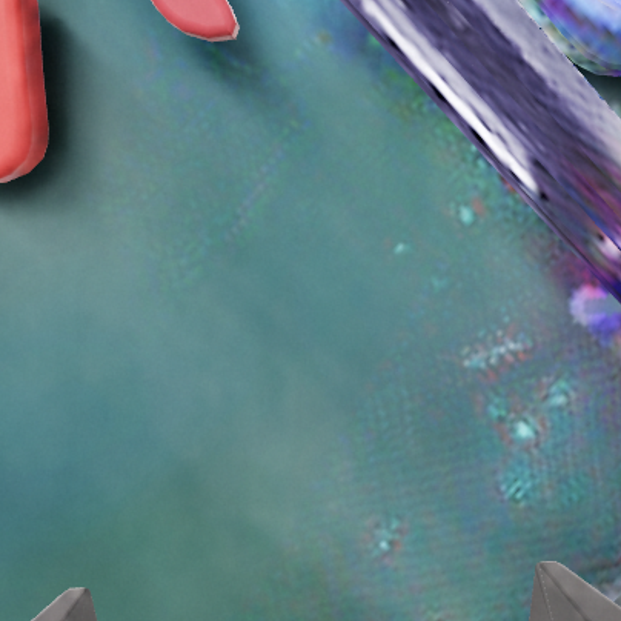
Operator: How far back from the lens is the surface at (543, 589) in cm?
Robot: 9.8
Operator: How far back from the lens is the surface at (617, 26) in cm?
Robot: 20.9
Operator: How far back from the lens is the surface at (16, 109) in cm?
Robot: 19.5
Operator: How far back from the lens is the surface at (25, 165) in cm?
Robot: 20.4
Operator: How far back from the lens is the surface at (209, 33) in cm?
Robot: 19.3
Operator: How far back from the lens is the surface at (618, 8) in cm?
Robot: 21.1
